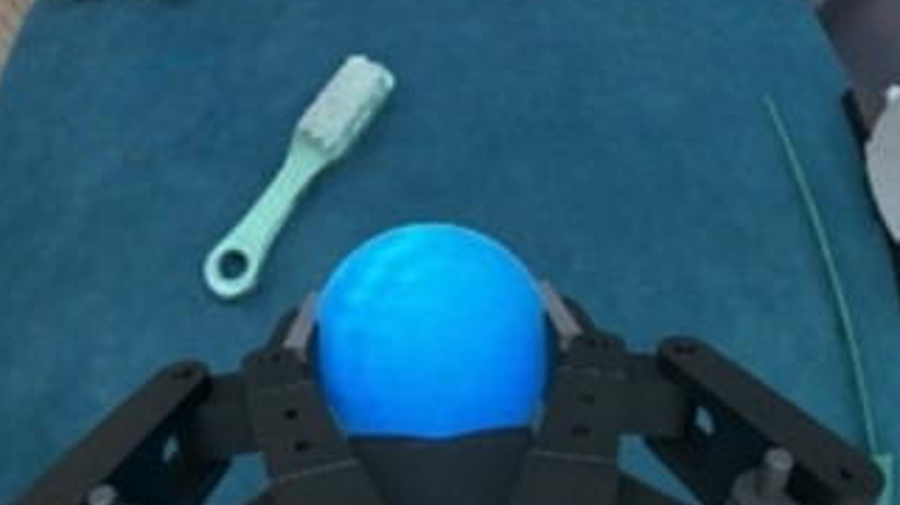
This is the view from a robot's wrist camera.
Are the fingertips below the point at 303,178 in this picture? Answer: yes
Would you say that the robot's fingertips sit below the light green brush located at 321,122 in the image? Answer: yes
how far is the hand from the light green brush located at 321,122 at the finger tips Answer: 6.9 inches
